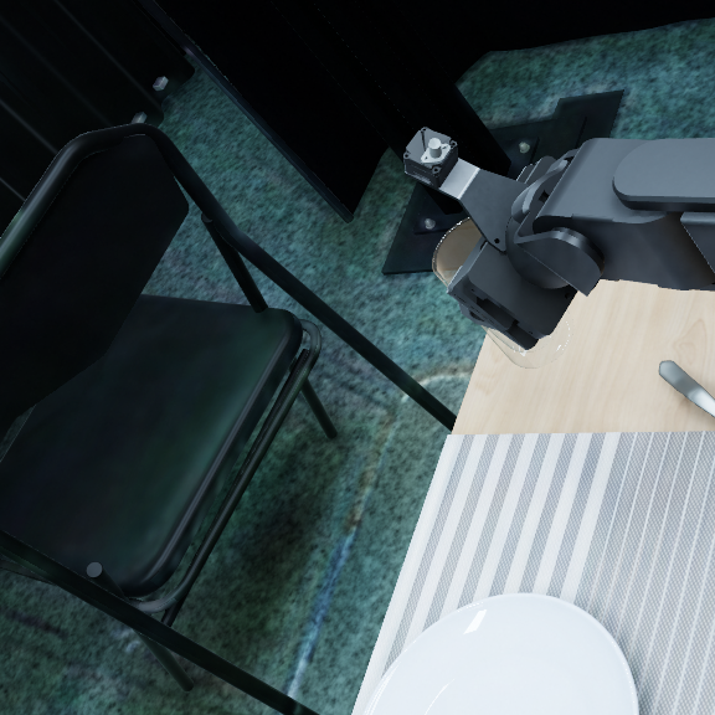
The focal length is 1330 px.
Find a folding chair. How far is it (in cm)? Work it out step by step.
Pixel: (88, 497)
Endpoints: (78, 598), (293, 275)
Size in the image = √((293 − 78)² + (598 − 275)²) = 388 px
Physical size ≈ 47.2 cm
Depth = focal length × physical size ÷ size in the image = 1330 × 47.2 ÷ 388 = 161.8 cm
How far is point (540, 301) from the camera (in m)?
0.829
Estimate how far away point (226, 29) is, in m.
2.269
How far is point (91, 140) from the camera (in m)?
1.422
